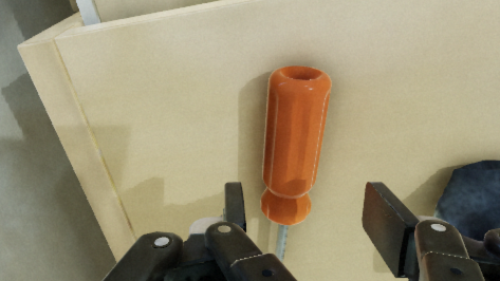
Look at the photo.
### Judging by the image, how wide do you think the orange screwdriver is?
3.0 centimetres

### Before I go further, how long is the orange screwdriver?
8.7 centimetres

